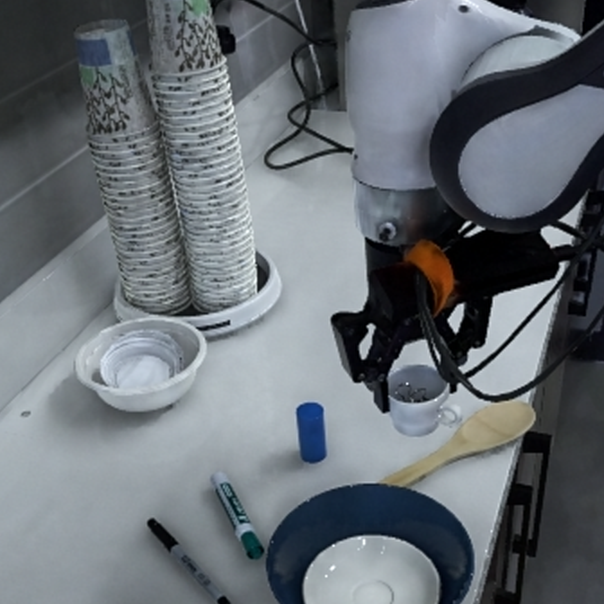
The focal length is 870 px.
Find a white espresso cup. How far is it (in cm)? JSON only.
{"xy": [426, 419], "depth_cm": 78.6}
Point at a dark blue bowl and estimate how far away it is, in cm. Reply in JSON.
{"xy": [380, 518], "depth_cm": 81.4}
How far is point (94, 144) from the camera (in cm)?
103.3
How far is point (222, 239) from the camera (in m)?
1.093
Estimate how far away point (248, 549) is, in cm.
81.9
